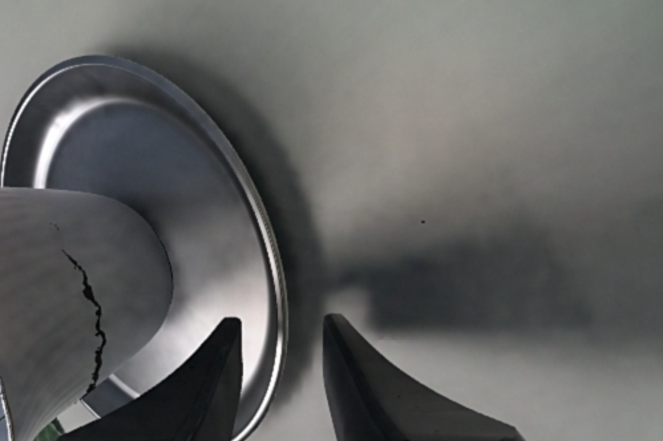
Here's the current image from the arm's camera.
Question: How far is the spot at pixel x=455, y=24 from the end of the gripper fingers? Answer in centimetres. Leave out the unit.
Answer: 10.8

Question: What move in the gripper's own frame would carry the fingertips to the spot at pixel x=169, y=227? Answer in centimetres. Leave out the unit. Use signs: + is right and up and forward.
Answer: (-5.4, 2.3, 5.8)

